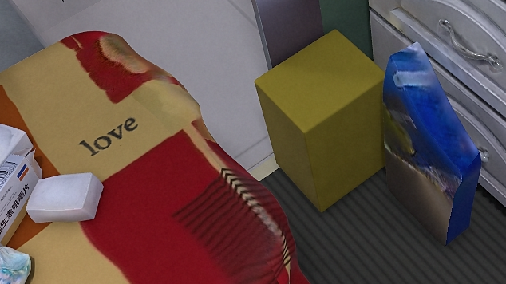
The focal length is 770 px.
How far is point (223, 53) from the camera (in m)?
1.619
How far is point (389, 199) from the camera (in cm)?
135.0
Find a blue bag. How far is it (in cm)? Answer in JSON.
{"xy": [419, 119], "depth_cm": 109.4}
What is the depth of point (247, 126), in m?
1.487
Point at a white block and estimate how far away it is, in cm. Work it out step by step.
Location: (71, 192)
Edge pixels: (28, 201), (100, 195)
Size in the image = √((100 - 28)² + (201 - 195)²) = 72 px
Actual size ≈ 6.8 cm
Distance from the camera = focal length · actual size / size in the image = 770 · 6.8 / 72 = 72.7 cm
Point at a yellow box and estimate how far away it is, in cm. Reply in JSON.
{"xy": [334, 136], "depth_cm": 122.1}
